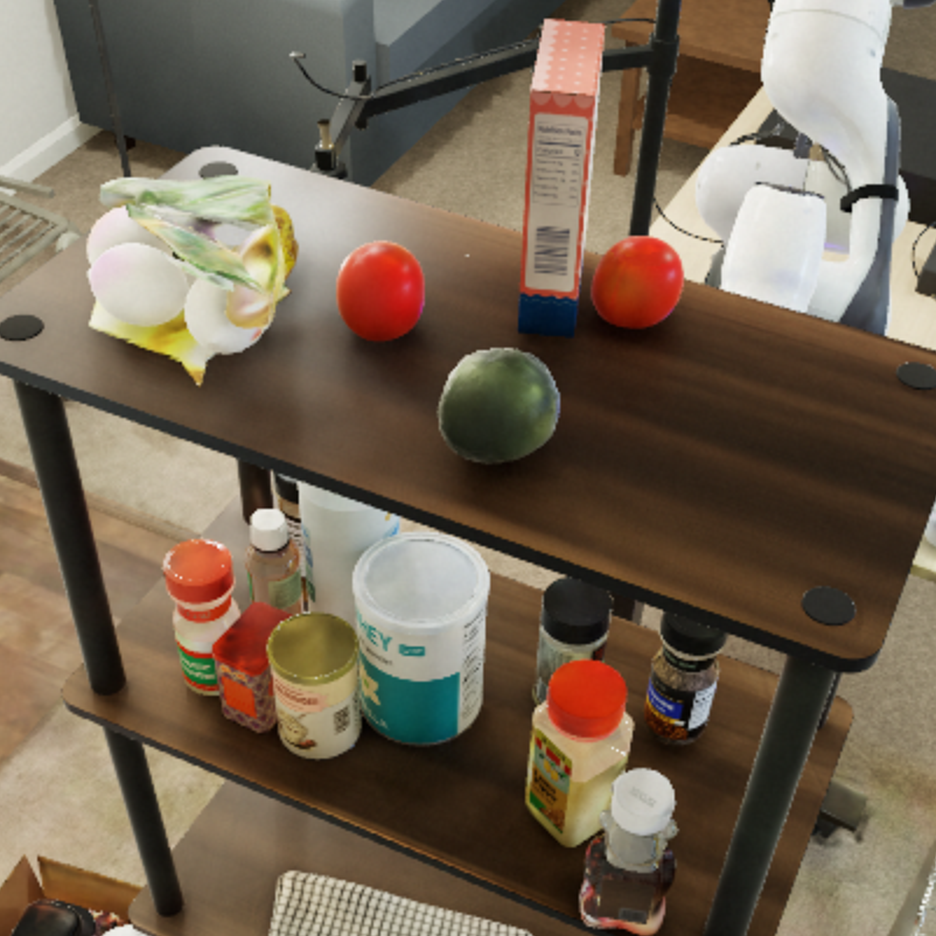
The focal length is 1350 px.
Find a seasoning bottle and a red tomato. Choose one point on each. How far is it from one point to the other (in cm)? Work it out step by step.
Seasoning bottle: at (577, 764), depth ~ 94.8 cm
Red tomato: at (633, 295), depth ~ 86.3 cm
Difference across the image ~ 31.1 cm
Depth difference = 94.8 - 86.3 = 8.5 cm
Straight-line distance = sqrt(difference across the image**2 + depth difference**2) = sqrt(31.1**2 + 8.5**2) = 32.2 cm
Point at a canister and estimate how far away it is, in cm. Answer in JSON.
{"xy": [411, 689], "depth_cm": 103.6}
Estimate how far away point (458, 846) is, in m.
1.022
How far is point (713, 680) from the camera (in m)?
1.052
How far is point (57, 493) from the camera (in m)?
0.946
